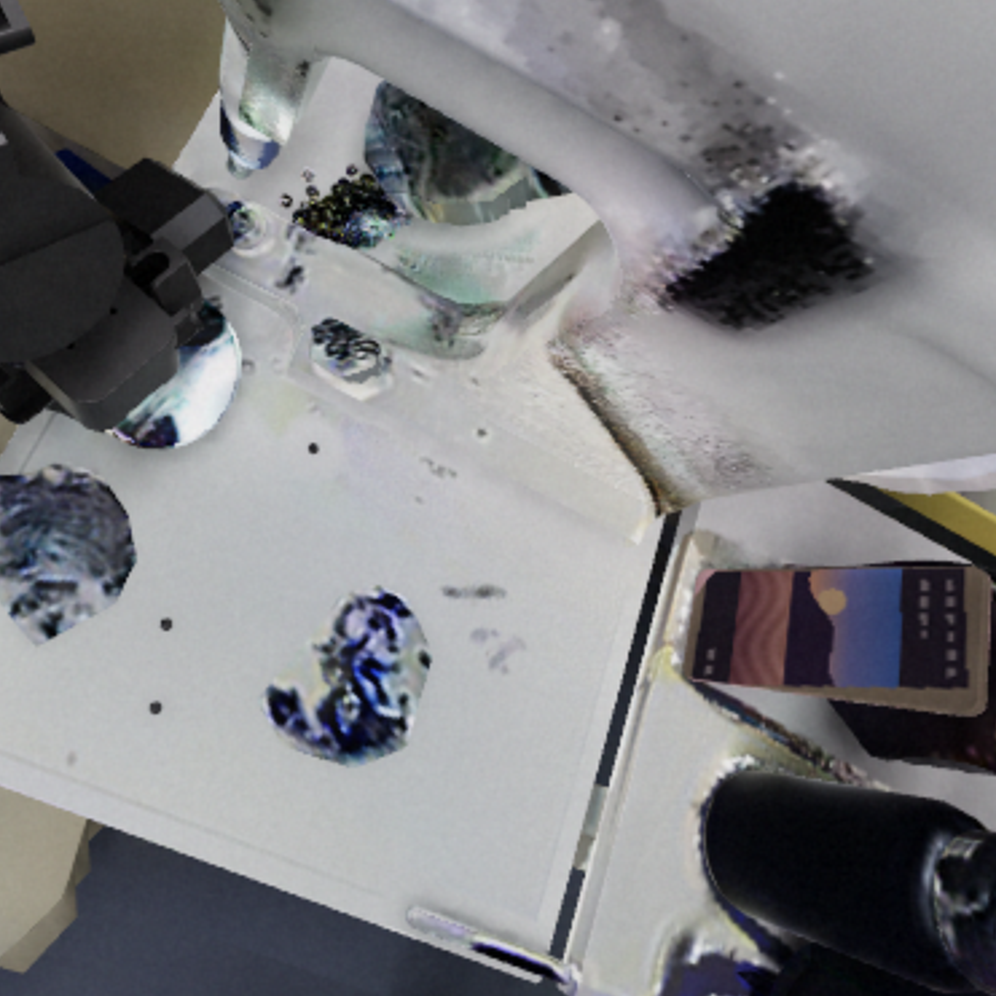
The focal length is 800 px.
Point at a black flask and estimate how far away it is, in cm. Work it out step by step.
Pixel: (881, 879)
Opposite edges: (834, 949), (861, 787)
Size in the image = √((861 − 834)² + (949 − 787)²) = 164 px
Real size ≈ 8.0 cm
Distance = focal length × real size ÷ size in the image = 800 × 8.0 ÷ 164 = 39.0 cm
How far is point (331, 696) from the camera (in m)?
0.444
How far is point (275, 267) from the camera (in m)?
0.471
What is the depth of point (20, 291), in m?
0.221
